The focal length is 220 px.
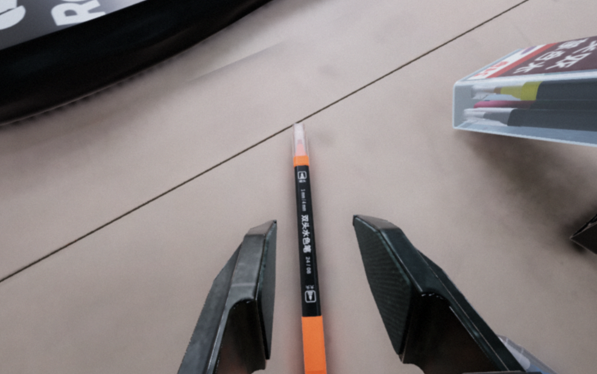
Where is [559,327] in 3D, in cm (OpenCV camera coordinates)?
(14.0, 7.5, 11.5)

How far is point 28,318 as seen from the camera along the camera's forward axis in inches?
4.57

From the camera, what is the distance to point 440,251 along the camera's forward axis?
0.131m

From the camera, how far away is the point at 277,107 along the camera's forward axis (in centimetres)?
17.5

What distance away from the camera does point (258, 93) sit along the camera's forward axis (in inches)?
7.12

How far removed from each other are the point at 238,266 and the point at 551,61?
195 millimetres

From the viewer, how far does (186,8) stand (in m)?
0.177

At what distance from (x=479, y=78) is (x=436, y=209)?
0.089 meters

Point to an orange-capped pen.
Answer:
(306, 241)

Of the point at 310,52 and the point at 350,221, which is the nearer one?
the point at 350,221

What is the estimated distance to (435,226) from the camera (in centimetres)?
13.7

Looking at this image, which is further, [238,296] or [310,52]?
[310,52]

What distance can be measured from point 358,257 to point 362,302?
2.4 centimetres

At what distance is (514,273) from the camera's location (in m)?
0.126

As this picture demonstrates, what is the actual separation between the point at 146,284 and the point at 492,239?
20.9cm

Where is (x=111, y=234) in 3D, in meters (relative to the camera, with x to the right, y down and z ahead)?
(-0.116, 0.029, 0.134)

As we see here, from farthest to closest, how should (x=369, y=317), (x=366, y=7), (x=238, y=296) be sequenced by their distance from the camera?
(x=366, y=7) > (x=369, y=317) > (x=238, y=296)

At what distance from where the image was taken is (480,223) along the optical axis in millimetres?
138
